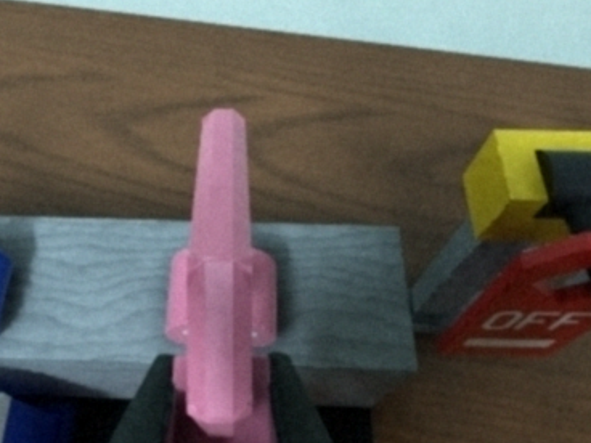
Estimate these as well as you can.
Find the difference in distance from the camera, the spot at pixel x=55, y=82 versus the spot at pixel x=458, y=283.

10.5 cm.

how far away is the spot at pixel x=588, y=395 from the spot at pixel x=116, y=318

24.4 cm or so.

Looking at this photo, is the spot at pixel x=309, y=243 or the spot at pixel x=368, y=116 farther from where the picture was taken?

The spot at pixel x=368, y=116 is deeper.

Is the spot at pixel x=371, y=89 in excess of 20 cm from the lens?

Yes

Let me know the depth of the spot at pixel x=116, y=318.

Close to 21.6 cm.

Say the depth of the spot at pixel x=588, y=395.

I'd estimate 31.5 cm.

